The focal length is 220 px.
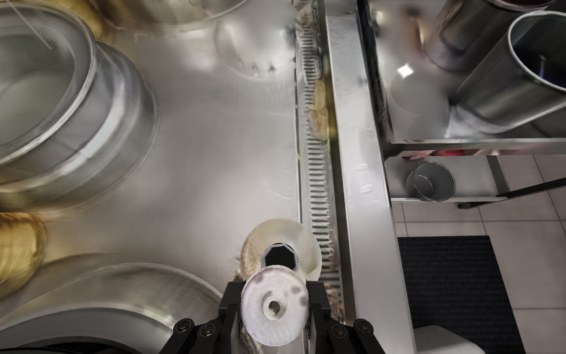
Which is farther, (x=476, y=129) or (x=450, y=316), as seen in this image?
(x=450, y=316)

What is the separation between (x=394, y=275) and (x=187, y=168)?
0.435 metres

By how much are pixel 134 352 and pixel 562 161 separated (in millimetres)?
2039

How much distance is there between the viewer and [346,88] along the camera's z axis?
450 mm

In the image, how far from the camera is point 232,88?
0.531 meters

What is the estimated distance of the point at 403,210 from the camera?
114.4cm

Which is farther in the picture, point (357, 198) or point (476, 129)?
point (476, 129)

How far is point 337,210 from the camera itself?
1.372 feet

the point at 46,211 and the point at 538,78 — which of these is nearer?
the point at 538,78

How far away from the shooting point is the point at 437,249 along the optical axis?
3.522 feet

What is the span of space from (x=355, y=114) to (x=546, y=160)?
1.574m

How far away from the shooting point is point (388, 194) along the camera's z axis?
37.8cm

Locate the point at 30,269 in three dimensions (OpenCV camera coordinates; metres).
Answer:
(-0.458, 0.168, 0.392)

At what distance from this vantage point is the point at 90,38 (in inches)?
14.22

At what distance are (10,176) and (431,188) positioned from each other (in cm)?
124.7

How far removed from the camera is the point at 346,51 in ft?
1.582

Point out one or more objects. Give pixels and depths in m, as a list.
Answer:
- dark grey bowl (429, 181): 0.969 m
- deep metal pot (533, 55): 0.435 m

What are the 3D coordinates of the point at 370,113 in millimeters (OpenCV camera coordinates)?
(173, -126, 430)
